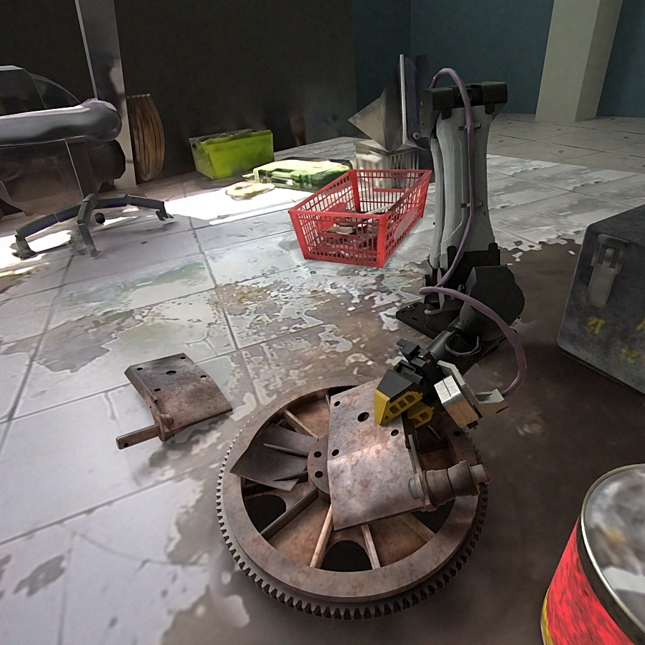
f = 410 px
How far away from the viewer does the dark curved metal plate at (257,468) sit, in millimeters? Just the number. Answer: 502
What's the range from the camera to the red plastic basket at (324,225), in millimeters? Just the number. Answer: 1186
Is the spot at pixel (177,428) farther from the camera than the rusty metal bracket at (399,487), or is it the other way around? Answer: spot at pixel (177,428)
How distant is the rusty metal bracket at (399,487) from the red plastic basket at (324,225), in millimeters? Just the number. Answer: 888
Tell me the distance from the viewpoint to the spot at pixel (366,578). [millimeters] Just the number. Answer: 382
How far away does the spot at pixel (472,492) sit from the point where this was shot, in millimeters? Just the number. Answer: 401
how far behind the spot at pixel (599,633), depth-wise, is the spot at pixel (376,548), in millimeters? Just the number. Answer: 148
